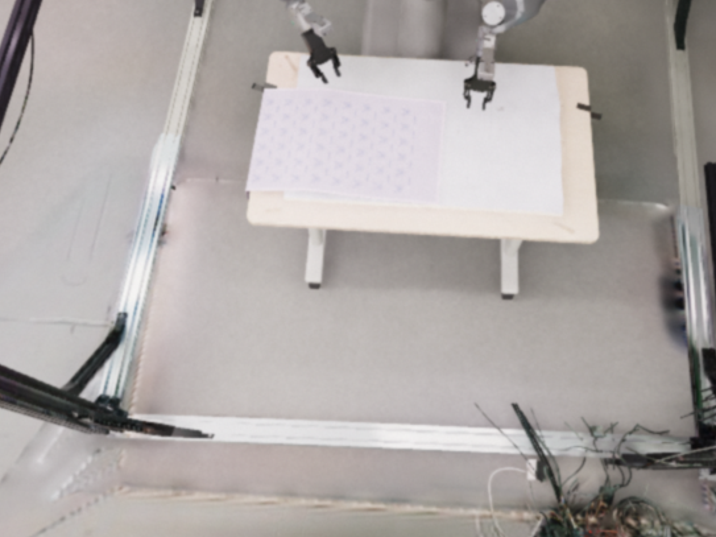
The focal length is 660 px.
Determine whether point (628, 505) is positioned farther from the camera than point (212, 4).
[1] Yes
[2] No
2
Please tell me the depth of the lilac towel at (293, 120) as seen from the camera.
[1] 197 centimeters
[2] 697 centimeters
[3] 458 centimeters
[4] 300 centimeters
1
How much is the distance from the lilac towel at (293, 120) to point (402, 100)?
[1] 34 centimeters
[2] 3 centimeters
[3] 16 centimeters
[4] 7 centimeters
1
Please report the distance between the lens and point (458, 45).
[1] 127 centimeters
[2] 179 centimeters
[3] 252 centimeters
3
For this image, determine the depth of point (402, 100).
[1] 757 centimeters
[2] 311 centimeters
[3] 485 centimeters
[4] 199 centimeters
4
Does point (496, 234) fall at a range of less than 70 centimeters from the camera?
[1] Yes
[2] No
2
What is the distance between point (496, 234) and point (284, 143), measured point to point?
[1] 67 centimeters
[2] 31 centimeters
1
